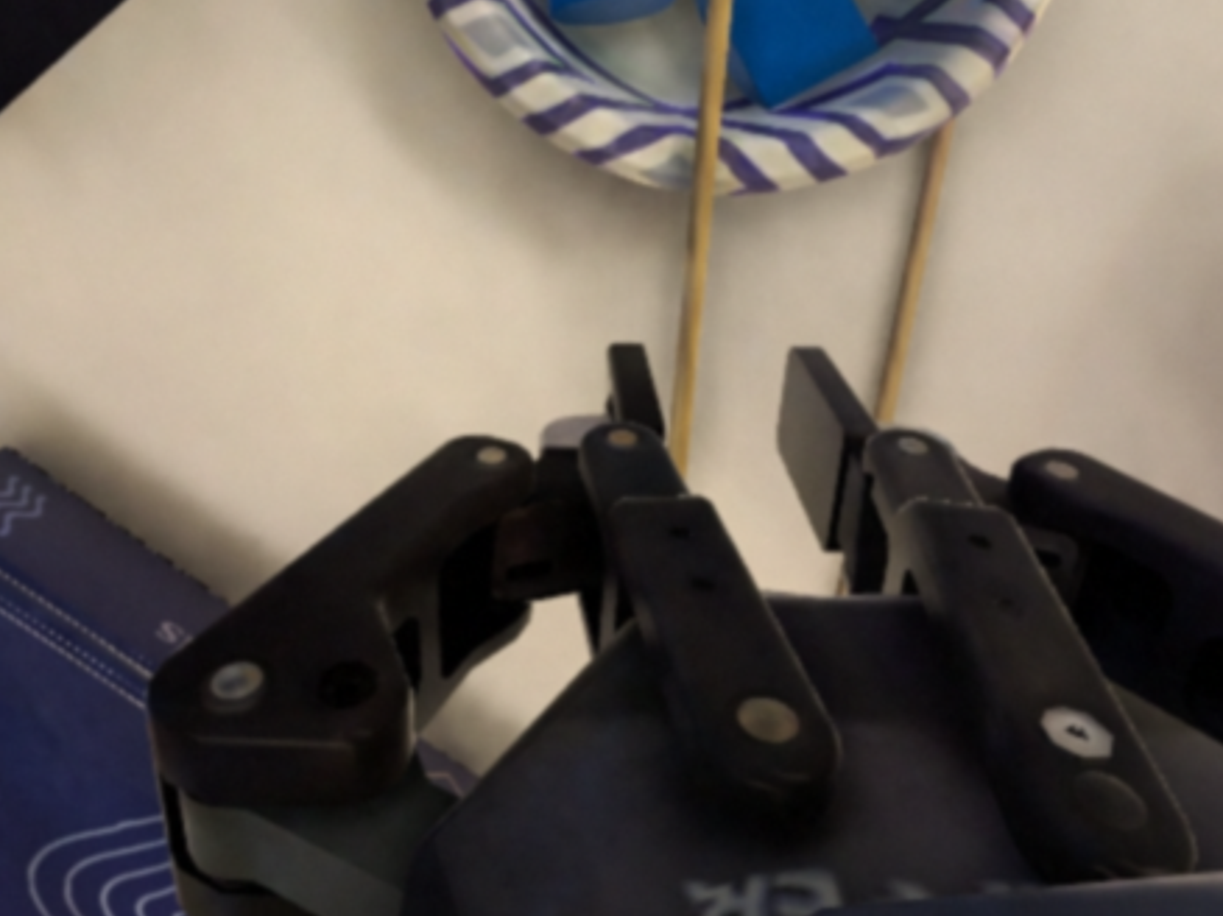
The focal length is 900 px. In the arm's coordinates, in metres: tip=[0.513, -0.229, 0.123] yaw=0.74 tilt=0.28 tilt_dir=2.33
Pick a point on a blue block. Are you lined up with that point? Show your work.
Blue block: pixel (799, 6)
Spot straight below the gripper: (683, 364)
Offset right in the picture: about 0.025 m
Offset up in the picture: about 0.084 m
Picture right, in the arm's axes = (cos(yaw), sin(yaw)) = (cos(0.74), sin(0.74)) = (0.738, 0.674)
Picture up, in the arm's axes = (-sin(yaw), cos(yaw)) = (-0.674, 0.738)
Move = offset right * picture right + offset up * picture up = 0.025 * (0.738, 0.674) + 0.084 * (-0.674, 0.738) = (-0.038, 0.079) m
Target = tip + move = (0.513, -0.229) + (-0.038, 0.079) = (0.475, -0.150) m
Distance to move = sqrt((-0.038)^2 + 0.079^2) = 0.088 m
Lined up (within 0.02 m)? 0.088 >= 0.02, so no
